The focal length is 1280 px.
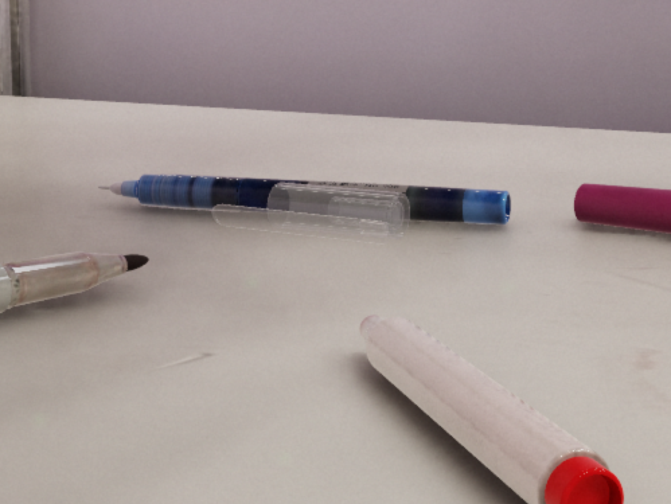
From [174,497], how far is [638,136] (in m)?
0.485

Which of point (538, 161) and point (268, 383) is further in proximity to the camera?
point (538, 161)

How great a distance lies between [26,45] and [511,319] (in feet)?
2.414

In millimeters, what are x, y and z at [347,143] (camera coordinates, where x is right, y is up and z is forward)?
(5, 49, 570)

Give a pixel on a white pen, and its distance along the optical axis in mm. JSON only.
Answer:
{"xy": [541, 471], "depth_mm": 146}

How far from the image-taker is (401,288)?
276mm

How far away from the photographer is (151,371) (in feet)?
0.704

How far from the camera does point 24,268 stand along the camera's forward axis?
0.831ft

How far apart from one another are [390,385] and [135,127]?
0.456 meters

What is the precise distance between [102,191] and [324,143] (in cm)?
16.9

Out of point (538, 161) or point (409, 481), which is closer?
point (409, 481)

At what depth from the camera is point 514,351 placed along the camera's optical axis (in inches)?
8.87

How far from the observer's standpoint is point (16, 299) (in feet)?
0.825

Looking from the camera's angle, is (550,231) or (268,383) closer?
(268,383)

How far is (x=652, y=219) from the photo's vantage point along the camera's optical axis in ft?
1.103

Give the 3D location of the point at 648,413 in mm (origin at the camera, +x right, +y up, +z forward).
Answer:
(47, -24, 191)

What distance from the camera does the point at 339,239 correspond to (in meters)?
0.333

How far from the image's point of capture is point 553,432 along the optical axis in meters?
0.152
